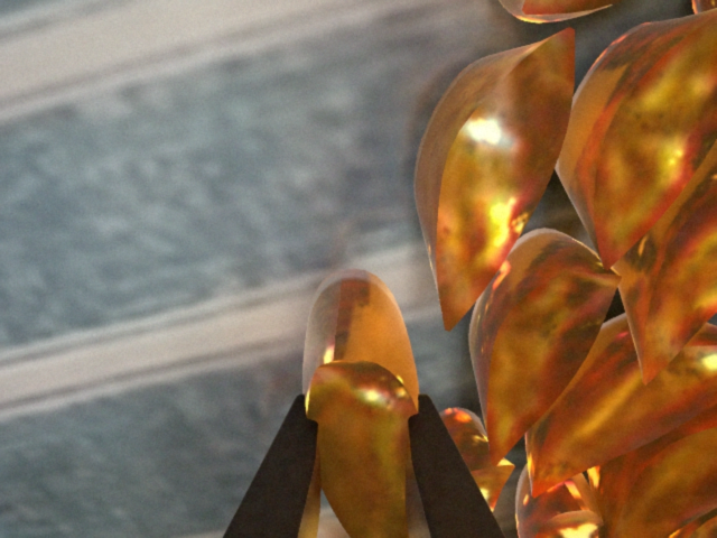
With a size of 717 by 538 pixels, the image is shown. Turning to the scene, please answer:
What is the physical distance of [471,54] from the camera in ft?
0.469

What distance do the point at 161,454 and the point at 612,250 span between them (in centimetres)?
13.6

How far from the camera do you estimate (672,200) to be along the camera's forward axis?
0.131 metres

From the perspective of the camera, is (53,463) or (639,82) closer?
(639,82)

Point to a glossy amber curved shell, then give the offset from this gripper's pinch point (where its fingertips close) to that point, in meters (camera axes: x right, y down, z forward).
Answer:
[357, 408], offset (-0.001, -0.003, -0.013)

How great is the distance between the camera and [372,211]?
6.22 inches

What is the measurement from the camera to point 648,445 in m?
0.164

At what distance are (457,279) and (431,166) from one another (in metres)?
0.025

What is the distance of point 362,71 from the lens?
14.5 centimetres

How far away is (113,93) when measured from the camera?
148 millimetres

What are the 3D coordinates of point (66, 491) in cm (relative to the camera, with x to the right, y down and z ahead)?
(-8.8, 6.7, 19.6)

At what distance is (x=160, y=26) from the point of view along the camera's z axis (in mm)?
142

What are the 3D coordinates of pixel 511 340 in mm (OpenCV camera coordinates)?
(34, 16, 144)

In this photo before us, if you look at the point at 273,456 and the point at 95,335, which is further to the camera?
the point at 95,335

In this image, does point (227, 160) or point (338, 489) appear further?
point (227, 160)

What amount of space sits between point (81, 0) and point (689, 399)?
6.43 inches

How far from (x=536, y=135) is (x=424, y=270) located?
5.2 centimetres

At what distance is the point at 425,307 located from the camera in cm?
16.8
